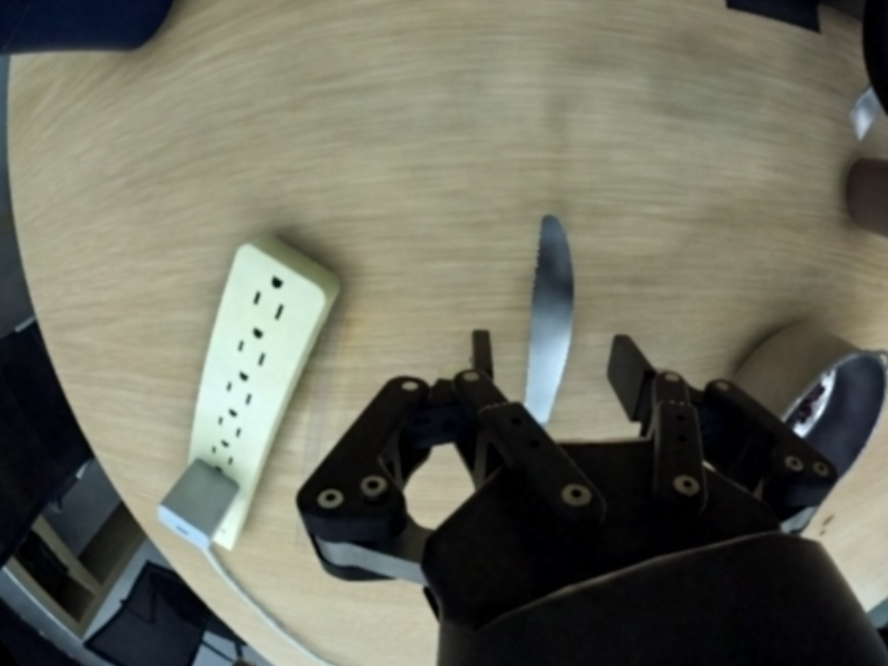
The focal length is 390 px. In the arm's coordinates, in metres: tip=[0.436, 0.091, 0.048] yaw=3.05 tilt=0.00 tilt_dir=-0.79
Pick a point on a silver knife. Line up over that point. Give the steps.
Silver knife: at (551, 362)
Spot straight below the gripper: (543, 332)
Offset right in the image ≈ 0.005 m
Offset up in the image ≈ -0.016 m
Image right, in the arm's axes = (cos(yaw), sin(yaw)) = (cos(3.05), sin(3.05)) = (-0.996, 0.091)
Image up, in the arm's axes = (-sin(yaw), cos(yaw)) = (-0.091, -0.996)
Move = offset right × image right + offset up × image up = 0.005 × (-0.996, 0.091) + (-0.016) × (-0.091, -0.996) = (-0.004, 0.016) m
Goal = tip + move = (0.436, 0.091) + (-0.004, 0.016) = (0.432, 0.107) m
Length of the move = √((-0.004)² + 0.016²) = 0.016 m
Lined up to begin with (within 0.02 m)? 0.016 < 0.02, so yes
